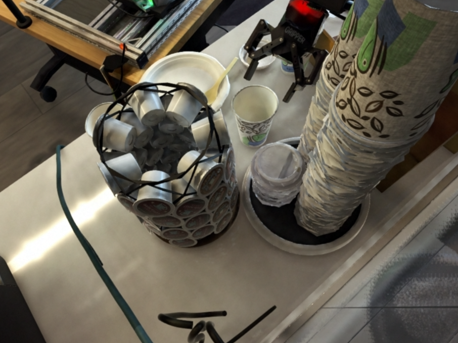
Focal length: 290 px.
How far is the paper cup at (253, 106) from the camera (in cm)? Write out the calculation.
Physical size ≈ 12.0 cm
Edge pixels: (241, 140), (262, 85)
Size in the image = √((262 - 241)² + (140 - 85)²) = 59 px
Depth = focal length × physical size / size in the image = 290 × 12.0 / 59 = 59.0 cm
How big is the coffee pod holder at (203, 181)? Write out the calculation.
Physical size ≈ 27.8 cm
Edge pixels: (155, 83), (177, 247)
Size in the image = √((177 - 155)² + (247 - 83)²) = 165 px
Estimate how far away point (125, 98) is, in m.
0.413
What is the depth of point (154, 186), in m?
0.341
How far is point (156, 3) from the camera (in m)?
0.868
